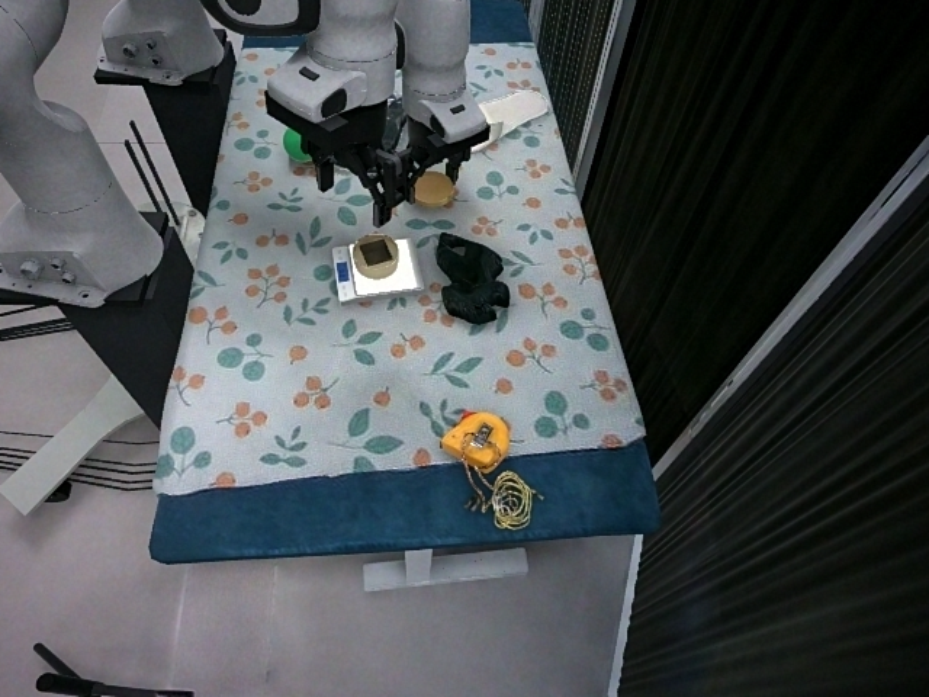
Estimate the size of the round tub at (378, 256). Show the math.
Real size: about 6.7 cm
Edges: (353, 257), (399, 257)
Apparent size = 399 - 353 = 46 px
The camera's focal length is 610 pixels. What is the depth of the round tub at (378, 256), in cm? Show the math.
Distance from the camera = focal length * real size / apparent size = 610 * 6.7 / 46 = 88.8 cm
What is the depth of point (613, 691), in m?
1.214
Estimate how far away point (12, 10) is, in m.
0.600
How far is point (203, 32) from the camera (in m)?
1.107
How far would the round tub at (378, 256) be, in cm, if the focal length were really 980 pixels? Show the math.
Distance from the camera = focal length * real size / apparent size = 980 * 6.7 / 46 = 142.7 cm
